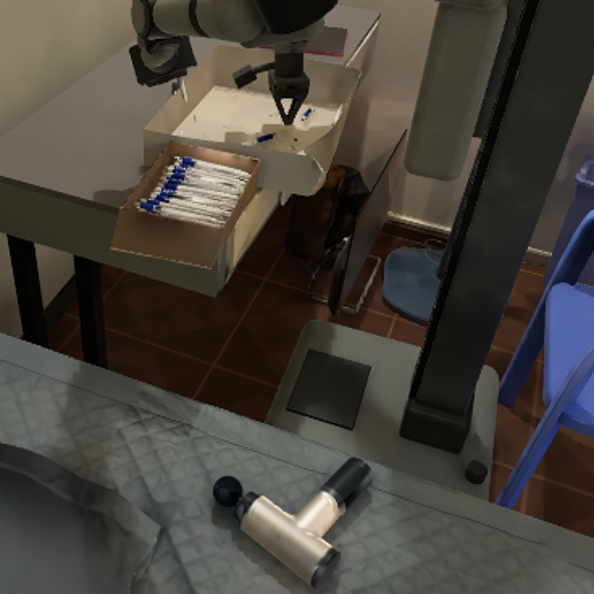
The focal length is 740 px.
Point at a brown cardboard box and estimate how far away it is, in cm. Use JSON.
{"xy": [205, 249], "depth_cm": 113.8}
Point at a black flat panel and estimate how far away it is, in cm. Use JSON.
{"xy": [376, 199], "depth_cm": 202.6}
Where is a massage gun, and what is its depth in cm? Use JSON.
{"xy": [286, 533], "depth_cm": 101.3}
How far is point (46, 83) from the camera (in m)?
1.724
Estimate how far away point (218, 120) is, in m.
1.534
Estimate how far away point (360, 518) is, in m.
1.097
